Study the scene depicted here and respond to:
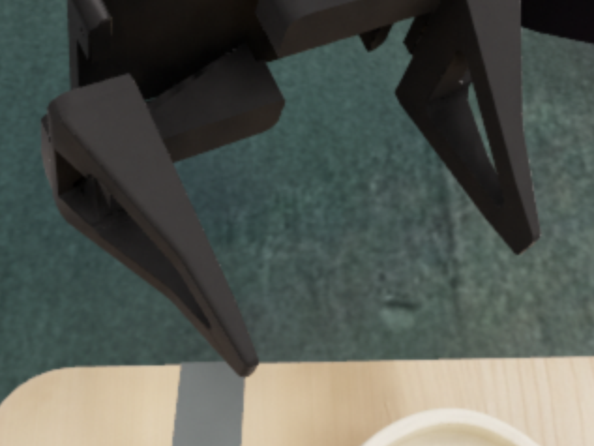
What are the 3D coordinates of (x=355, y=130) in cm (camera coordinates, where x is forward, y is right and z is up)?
(127.8, 7.3, 11.4)

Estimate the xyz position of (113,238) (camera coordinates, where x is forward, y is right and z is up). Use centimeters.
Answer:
(29.4, -5.0, -0.5)

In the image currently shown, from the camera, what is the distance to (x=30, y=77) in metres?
1.30

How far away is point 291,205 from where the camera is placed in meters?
1.21

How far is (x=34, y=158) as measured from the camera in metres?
1.23

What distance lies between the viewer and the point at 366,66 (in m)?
1.34

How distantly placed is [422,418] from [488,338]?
0.82 m

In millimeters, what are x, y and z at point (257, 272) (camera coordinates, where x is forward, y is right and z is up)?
(1147, -42, -56)

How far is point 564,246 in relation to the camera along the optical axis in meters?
1.18

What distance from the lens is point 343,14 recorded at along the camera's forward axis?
0.28 m

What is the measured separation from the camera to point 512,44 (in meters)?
0.29

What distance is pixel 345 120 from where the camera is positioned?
128.6 cm

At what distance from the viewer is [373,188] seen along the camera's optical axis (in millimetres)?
1225
